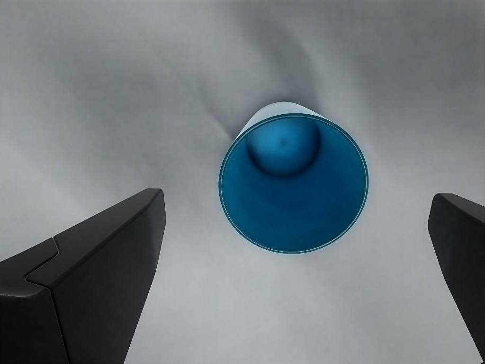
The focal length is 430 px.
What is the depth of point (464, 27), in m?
0.152
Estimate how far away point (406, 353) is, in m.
0.200
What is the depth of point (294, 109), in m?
0.123
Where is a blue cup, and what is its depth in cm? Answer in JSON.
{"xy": [309, 173], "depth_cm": 16.3}
